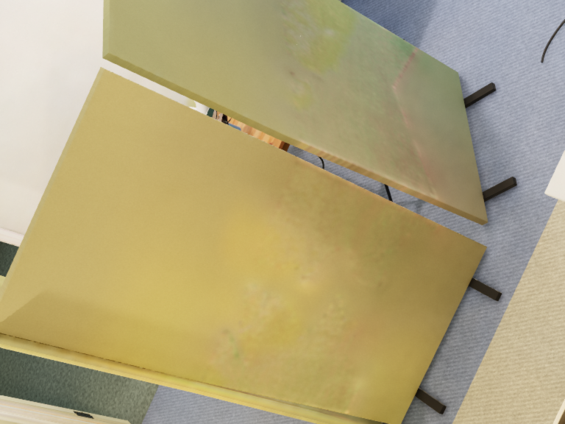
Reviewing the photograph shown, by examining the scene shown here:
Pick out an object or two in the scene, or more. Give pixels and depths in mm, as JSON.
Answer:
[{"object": "partition panel", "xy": [227, 46], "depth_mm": 3641}]

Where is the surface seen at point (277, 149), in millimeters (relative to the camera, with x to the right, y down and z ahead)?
(-17, -225, 3634)

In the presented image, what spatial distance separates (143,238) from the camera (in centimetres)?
344.7

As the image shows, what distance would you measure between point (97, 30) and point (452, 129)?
1804mm

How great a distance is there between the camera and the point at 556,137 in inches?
171.42

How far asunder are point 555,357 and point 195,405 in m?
2.289

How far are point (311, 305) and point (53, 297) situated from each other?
1078 mm

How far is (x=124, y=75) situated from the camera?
5.147 metres

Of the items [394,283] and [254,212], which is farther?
[394,283]

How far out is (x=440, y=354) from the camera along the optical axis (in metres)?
4.469

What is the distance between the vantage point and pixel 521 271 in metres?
4.281

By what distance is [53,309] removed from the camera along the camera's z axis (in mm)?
3343

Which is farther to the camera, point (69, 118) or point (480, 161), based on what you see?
point (69, 118)

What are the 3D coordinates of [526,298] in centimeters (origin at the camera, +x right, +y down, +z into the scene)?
(101.5, 36.0, 422.2)

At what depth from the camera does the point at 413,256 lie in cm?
418.6

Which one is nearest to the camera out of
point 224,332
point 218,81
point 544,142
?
point 218,81

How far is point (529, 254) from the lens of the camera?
4.277 meters

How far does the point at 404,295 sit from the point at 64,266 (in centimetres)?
154.0
